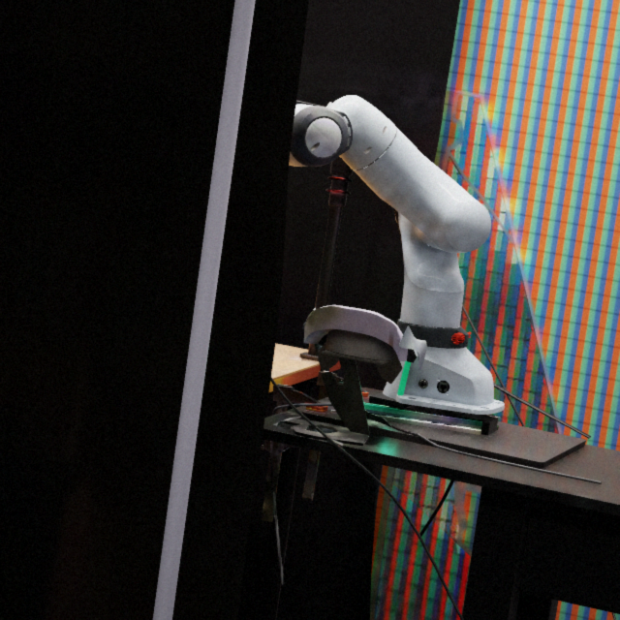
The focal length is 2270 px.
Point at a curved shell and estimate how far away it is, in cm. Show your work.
Location: (356, 325)
Edge pixels: (304, 331), (425, 355)
Span in pixels = √((425 - 304)² + (355 - 331)²) = 123 px
Actual span ≈ 22.3 cm
Depth = focal length · actual span / span in pixels = 2270 · 22.3 / 123 = 411.6 cm
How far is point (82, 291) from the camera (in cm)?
360.2
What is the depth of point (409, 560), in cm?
502.7
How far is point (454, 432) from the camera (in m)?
4.102
